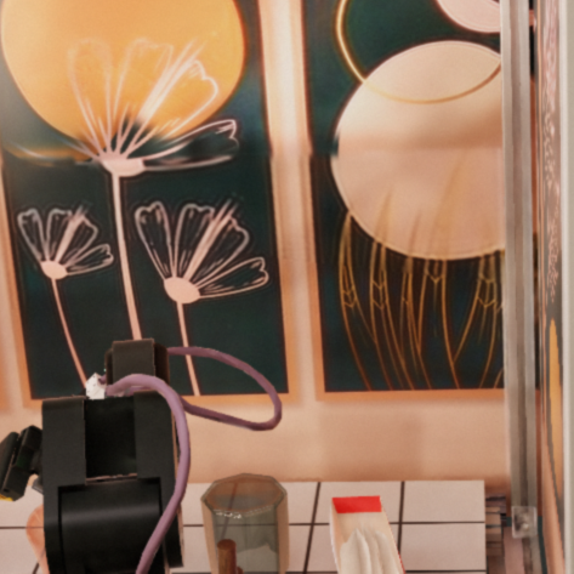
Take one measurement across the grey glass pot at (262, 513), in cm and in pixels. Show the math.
Real size ≈ 9.0 cm
Opposite edges: (203, 526), (288, 522)
Size in the image = √((288 - 203)² + (526 - 522)²) = 85 px
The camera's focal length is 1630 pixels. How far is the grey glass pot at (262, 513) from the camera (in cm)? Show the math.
Distance from the camera = focal length × real size / size in the image = 1630 × 9.0 / 85 = 172.6 cm
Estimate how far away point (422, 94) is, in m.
1.781
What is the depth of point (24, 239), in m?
1.875
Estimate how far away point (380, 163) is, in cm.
181.2
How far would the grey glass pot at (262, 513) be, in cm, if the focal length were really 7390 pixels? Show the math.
Distance from the camera = focal length × real size / size in the image = 7390 × 9.0 / 85 = 782.5 cm
